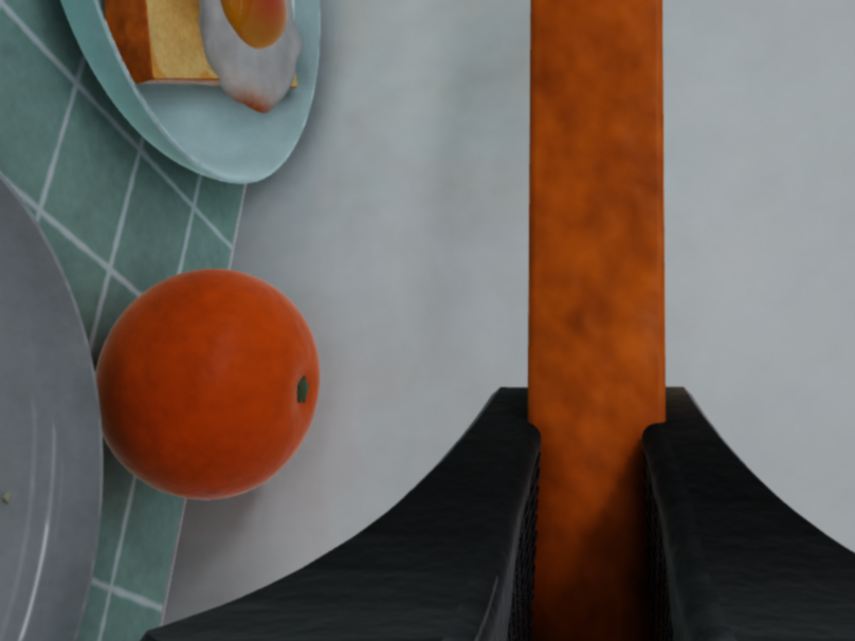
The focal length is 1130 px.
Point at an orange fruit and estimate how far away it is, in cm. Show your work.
Pixel: (241, 403)
Edge pixels: (207, 268), (207, 500)
Apparent size = 500 - 268 = 232 px
True size ~ 7.2 cm
Depth = focal length * true size / apparent size = 1130 * 7.2 / 232 = 35.1 cm
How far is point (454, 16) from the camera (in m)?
0.51
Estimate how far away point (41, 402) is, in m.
0.32
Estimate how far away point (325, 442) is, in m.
0.42
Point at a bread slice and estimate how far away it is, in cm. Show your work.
Pixel: (608, 610)
Edge pixels: (529, 281), (664, 281)
Apparent size = 664 - 529 = 135 px
True size ~ 1.5 cm
Depth = focal length * true size / apparent size = 1130 * 1.5 / 135 = 12.6 cm
